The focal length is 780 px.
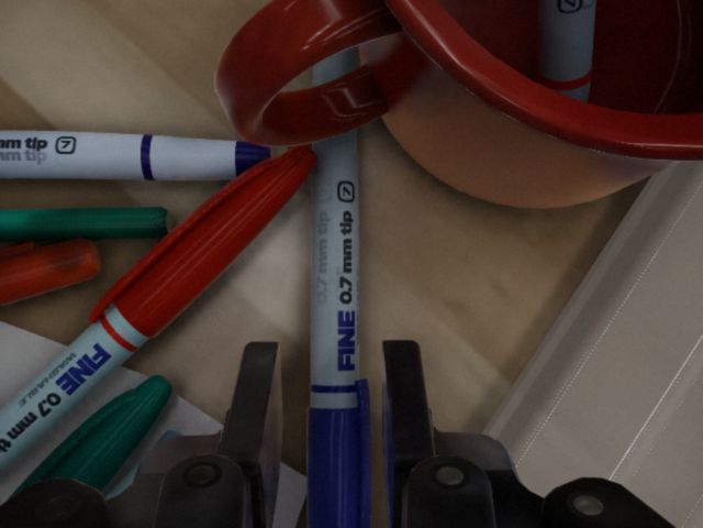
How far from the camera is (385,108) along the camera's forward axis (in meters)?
0.157

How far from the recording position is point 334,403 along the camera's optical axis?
0.164m

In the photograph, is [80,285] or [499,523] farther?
[80,285]

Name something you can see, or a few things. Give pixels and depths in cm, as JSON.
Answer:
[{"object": "blue-capped marker", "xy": [327, 282], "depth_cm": 16.6}, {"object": "thin green pen", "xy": [56, 228], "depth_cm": 17.0}, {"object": "red-capped marker", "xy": [31, 417], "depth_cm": 16.2}]

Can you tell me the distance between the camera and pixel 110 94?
17.9 cm

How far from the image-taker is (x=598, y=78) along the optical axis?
0.572 feet

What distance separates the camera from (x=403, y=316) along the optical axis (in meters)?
0.176

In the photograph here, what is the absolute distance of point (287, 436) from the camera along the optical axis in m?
0.175

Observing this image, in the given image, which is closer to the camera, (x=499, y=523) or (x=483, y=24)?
(x=499, y=523)

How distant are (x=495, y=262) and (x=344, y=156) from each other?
0.138 feet

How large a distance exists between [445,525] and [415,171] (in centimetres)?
9.4

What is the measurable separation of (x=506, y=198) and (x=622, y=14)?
5.3cm

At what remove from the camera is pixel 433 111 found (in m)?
0.131

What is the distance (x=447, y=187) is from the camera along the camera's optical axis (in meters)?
0.178

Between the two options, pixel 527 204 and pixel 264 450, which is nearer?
pixel 264 450

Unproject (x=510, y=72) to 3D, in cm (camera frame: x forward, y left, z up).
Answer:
(10.0, -2.0, 2.5)

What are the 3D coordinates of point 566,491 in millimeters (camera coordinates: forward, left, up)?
(108, -30, -32)

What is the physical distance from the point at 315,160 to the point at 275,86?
2.08 inches
